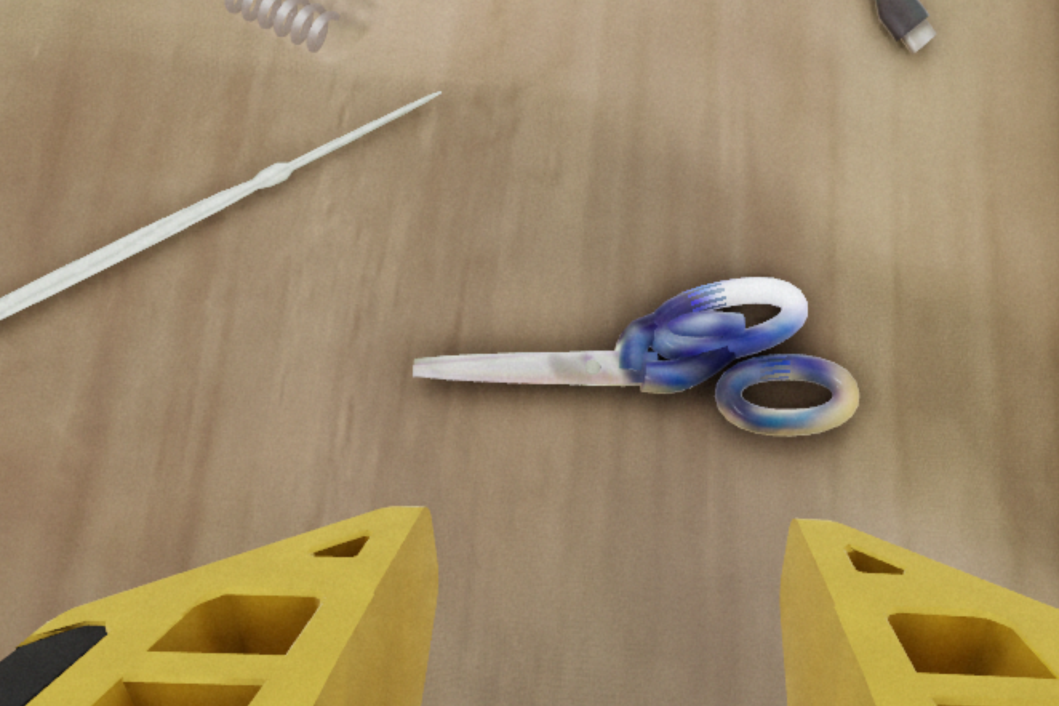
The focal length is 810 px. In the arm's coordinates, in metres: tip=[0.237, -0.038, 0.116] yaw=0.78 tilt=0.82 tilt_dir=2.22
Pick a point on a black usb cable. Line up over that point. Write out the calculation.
Black usb cable: pixel (903, 7)
Going straight down, the gripper lands at: (542, 526)
Gap right in the image ≈ 0.116 m
Gap up in the image ≈ 0.181 m
Image right, in the arm's axes = (cos(yaw), sin(yaw)) = (cos(0.78), sin(0.78)) = (0.711, 0.703)
Image up, in the arm's axes = (-sin(yaw), cos(yaw)) = (-0.703, 0.711)
Move = gap right × image right + gap up × image up = 0.116 × (0.711, 0.703) + 0.181 × (-0.703, 0.711) = (-0.045, 0.210) m
Goal = tip + move = (0.237, -0.038) + (-0.045, 0.210) = (0.192, 0.172) m
Distance to move = √((-0.045)² + 0.210²) = 0.215 m
Already lined up (within 0.02 m)? 0.215 ≥ 0.02, so no
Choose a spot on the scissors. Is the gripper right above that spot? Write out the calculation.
Scissors: pixel (704, 335)
Going straight down, the gripper lands at: (542, 526)
Gap right in the image ≈ 0.046 m
Gap up in the image ≈ 0.058 m
Image right, in the arm's axes = (cos(yaw), sin(yaw)) = (cos(0.78), sin(0.78)) = (0.711, 0.703)
Image up, in the arm's axes = (-sin(yaw), cos(yaw)) = (-0.703, 0.711)
Move = gap right × image right + gap up × image up = 0.046 × (0.711, 0.703) + 0.058 × (-0.703, 0.711) = (-0.008, 0.074) m
Goal = tip + move = (0.237, -0.038) + (-0.008, 0.074) = (0.229, 0.036) m
Distance to move = √((-0.008)² + 0.074²) = 0.074 m
Lined up (within 0.02 m)? 0.074 ≥ 0.02, so no
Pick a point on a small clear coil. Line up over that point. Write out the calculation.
Small clear coil: pixel (312, 31)
Going straight down, the gripper lands at: (542, 526)
Gap right in the image ≈ -0.079 m
Gap up in the image ≈ 0.145 m
Image right, in the arm's axes = (cos(yaw), sin(yaw)) = (cos(0.78), sin(0.78)) = (0.711, 0.703)
Image up, in the arm's axes = (-sin(yaw), cos(yaw)) = (-0.703, 0.711)
Move = gap right × image right + gap up × image up = -0.079 × (0.711, 0.703) + 0.145 × (-0.703, 0.711) = (-0.158, 0.048) m
Goal = tip + move = (0.237, -0.038) + (-0.158, 0.048) = (0.079, 0.010) m
Distance to move = √((-0.158)² + 0.048²) = 0.165 m
Already lined up (within 0.02 m)? 0.165 ≥ 0.02, so no
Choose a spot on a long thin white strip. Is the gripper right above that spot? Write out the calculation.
Long thin white strip: pixel (154, 229)
Going straight down, the gripper lands at: (542, 526)
Gap right in the image ≈ -0.119 m
Gap up in the image ≈ 0.080 m
Image right, in the arm's axes = (cos(yaw), sin(yaw)) = (cos(0.78), sin(0.78)) = (0.711, 0.703)
Image up, in the arm's axes = (-sin(yaw), cos(yaw)) = (-0.703, 0.711)
Move = gap right × image right + gap up × image up = -0.119 × (0.711, 0.703) + 0.080 × (-0.703, 0.711) = (-0.141, -0.027) m
Goal = tip + move = (0.237, -0.038) + (-0.141, -0.027) = (0.096, -0.065) m
Distance to move = √((-0.141)² + (-0.027)²) = 0.144 m
Lined up (within 0.02 m)? 0.144 ≥ 0.02, so no
